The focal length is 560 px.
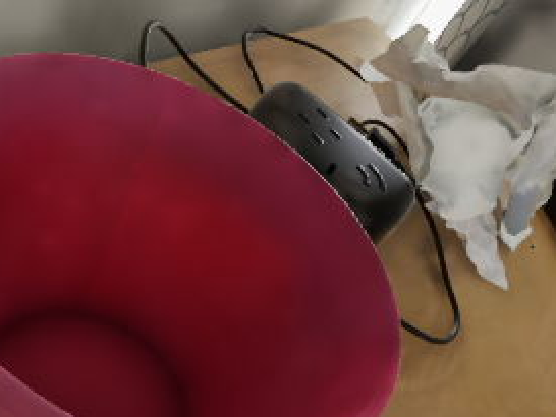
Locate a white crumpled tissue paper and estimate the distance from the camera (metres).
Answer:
(453, 127), 0.363 metres

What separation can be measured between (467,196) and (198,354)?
0.252 metres

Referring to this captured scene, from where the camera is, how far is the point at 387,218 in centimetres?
27.9

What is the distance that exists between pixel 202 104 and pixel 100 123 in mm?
19

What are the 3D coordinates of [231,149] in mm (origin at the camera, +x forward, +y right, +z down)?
(114, -10, -10)

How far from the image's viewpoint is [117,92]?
104 millimetres

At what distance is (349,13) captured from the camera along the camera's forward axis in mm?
711

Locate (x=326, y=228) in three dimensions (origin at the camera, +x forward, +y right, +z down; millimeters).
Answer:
(109, 9, 5)

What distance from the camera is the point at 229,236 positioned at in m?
0.120

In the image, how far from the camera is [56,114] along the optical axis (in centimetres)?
9.8

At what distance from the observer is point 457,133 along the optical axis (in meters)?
0.358

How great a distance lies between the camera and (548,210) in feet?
1.713

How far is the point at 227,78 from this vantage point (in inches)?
14.98
